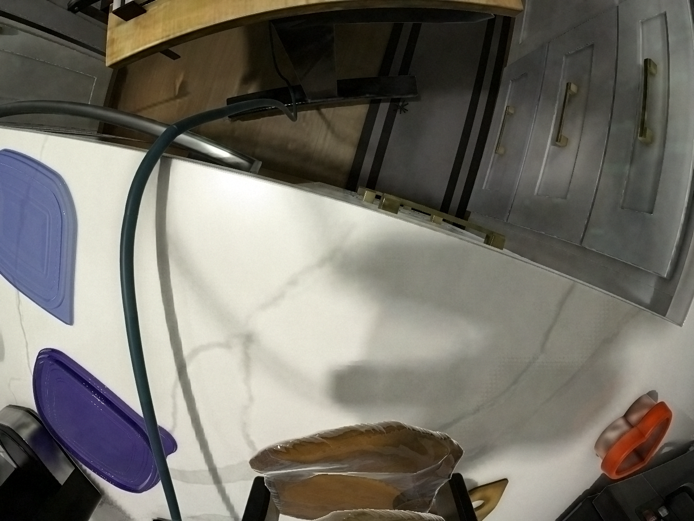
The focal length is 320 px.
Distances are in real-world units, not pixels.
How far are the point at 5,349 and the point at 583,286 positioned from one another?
0.56 meters

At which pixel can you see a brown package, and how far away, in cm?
(319, 481), 8.4 cm

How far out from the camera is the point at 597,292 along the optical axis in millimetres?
185

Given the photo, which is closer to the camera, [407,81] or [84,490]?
[84,490]

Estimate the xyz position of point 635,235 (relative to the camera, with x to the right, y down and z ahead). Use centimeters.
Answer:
(40.8, -3.5, 31.3)

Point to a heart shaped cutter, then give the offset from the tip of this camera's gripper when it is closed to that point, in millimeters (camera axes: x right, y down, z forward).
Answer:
(618, 456), offset (271, 113, 88)

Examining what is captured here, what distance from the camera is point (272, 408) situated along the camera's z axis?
7.93 inches

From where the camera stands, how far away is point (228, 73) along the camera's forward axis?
939 mm

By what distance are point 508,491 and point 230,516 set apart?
0.30 meters

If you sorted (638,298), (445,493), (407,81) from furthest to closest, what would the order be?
(407,81) > (638,298) > (445,493)

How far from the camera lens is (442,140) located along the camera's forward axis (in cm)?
101.1

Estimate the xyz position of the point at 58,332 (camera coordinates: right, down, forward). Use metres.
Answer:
(-0.251, 0.063, 0.187)

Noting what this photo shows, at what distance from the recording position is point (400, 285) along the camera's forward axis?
0.18 m

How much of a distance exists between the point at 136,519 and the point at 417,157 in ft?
3.86

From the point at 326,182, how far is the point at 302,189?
35.97 inches

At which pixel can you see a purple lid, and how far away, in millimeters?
(103, 430), 209 millimeters

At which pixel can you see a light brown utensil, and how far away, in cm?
[486, 494], 23.3 cm

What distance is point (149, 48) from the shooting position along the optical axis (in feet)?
1.00

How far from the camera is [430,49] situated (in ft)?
3.03

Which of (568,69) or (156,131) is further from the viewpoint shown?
(568,69)

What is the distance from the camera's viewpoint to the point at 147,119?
0.783 ft
